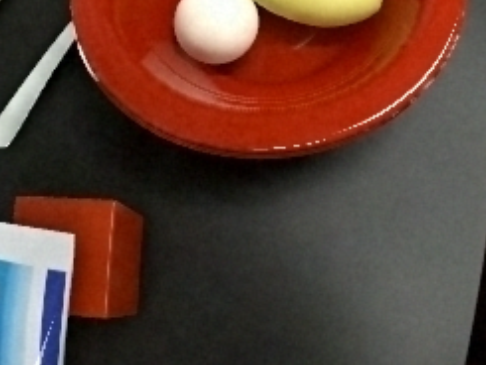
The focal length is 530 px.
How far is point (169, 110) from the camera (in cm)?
20.1
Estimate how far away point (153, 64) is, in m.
0.215
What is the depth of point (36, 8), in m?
0.266
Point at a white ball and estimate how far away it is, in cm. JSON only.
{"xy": [215, 22], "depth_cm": 21.6}
